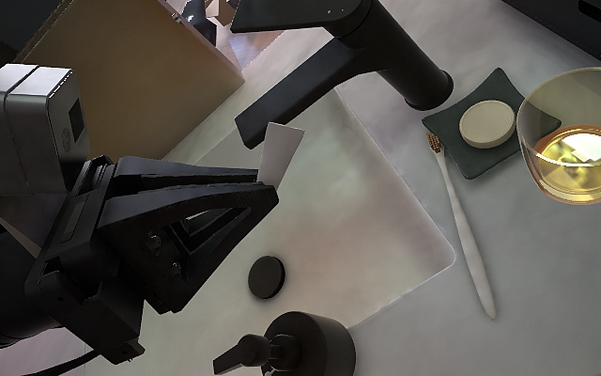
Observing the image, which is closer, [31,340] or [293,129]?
[293,129]

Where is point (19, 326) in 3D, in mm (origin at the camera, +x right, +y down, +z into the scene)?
(-137, 67, 176)

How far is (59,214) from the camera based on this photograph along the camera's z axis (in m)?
0.174

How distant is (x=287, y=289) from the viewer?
1.822 ft

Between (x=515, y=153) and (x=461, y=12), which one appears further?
(x=461, y=12)

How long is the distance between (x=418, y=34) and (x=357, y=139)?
173 millimetres

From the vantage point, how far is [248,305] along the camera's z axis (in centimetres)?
58.7

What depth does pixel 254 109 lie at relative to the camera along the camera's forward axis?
34.1 centimetres

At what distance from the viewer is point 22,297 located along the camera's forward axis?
0.554ft

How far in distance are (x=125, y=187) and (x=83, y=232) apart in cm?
4.1

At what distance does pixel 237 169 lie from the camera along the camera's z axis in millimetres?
200

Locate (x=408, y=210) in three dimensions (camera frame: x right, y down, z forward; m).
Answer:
(0.138, 0.028, 0.460)

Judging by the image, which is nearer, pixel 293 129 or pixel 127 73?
pixel 293 129

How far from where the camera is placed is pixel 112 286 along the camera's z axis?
6.30 inches

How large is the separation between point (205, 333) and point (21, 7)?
1.713 feet

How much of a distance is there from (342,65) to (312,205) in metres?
0.312

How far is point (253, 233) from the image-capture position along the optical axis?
635 millimetres
